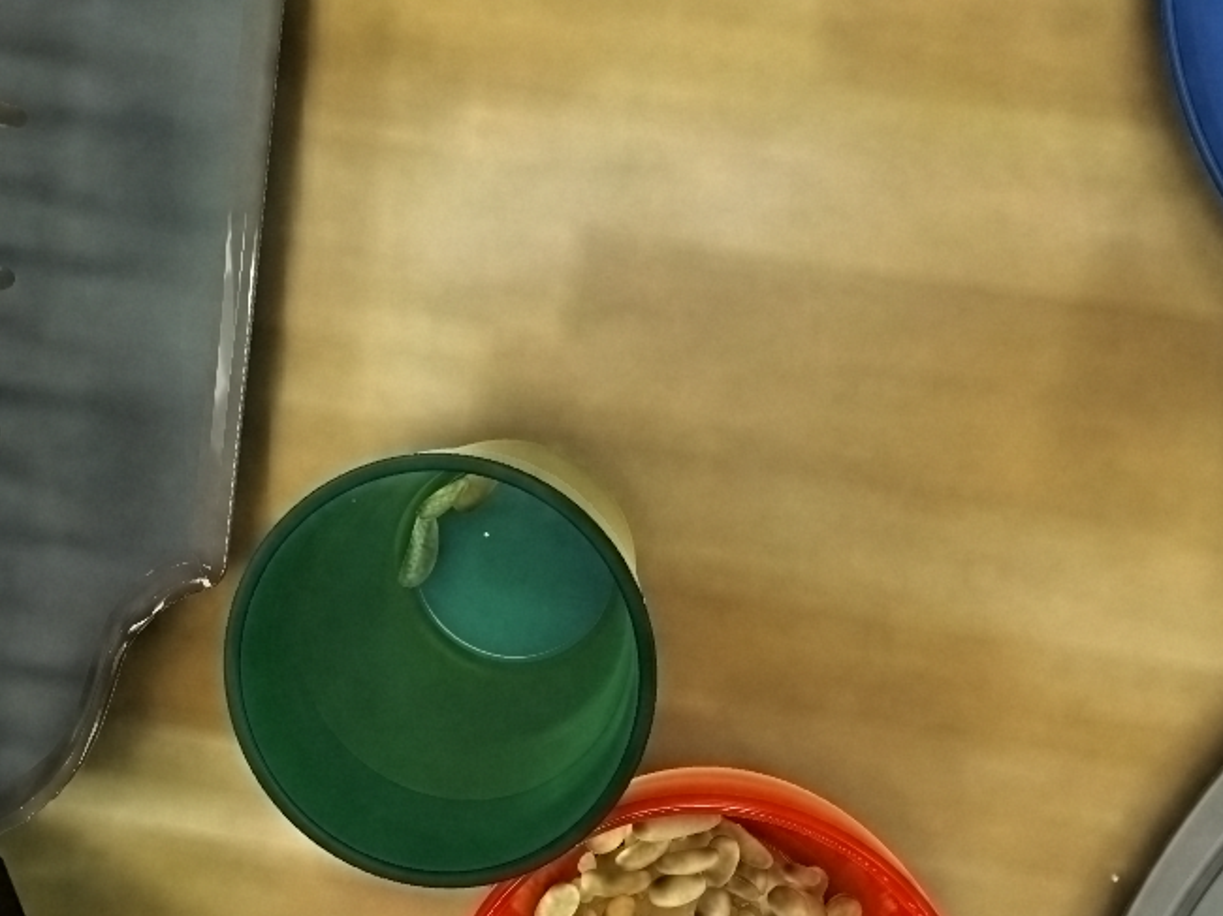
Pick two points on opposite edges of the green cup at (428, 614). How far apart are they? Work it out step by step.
Physical span ≈ 7.6 cm
Opposite edges: (397, 457), (483, 885)
Span in pixels = √((483 - 397)² + (885 - 457)²) = 437 px
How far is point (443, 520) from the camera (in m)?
0.300
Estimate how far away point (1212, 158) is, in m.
0.265
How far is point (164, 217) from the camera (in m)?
0.284
